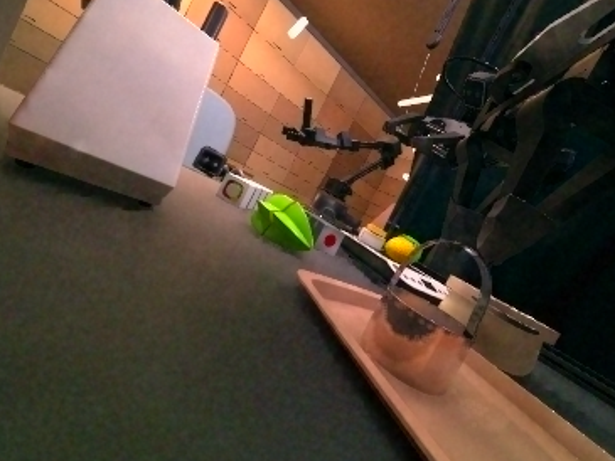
sensor-to-silver biscuit cutter at column 410, row 350 distance - 12.9 centimetres.
depth at the point at column 428, row 233 - 83.1 centimetres.
the silver biscuit cutter at column 410, row 350 to the toy knife at column 218, row 15 straight line - 30.3 centimetres.
the white knife block at column 130, row 52 observed depth - 20.4 centimetres.
depth of the point at column 2, row 281 - 9.4 centimetres.
